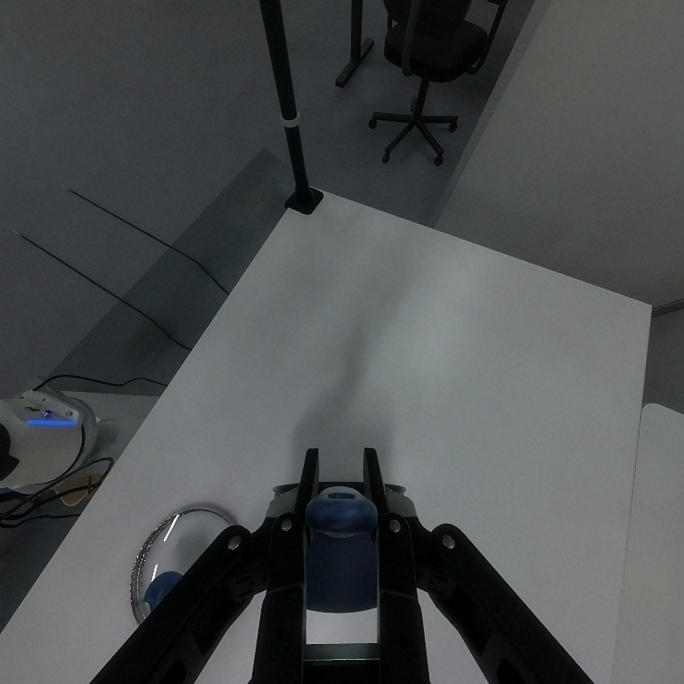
Point (491, 199) or point (566, 517): which one is farther away from the camera? Point (491, 199).
How far away from the viewer does point (230, 430) sit in cm? 40.4 cm.
Okay, how far behind point (264, 532) does point (482, 284) sit in cm? 38.6 cm.
what is distance between point (230, 430) and point (566, 517)
Use cm. 57.2 cm.
Tell me the distance between point (482, 284) and point (491, 199). Use cm. 64.7 cm.
From this vantage point, how far off is point (313, 656) in cm? 6.1 cm.
Point (682, 439) from point (264, 532), distance in cm? 69.0 cm.
Point (682, 439) is how far from the camera in cm? 38.8 cm.
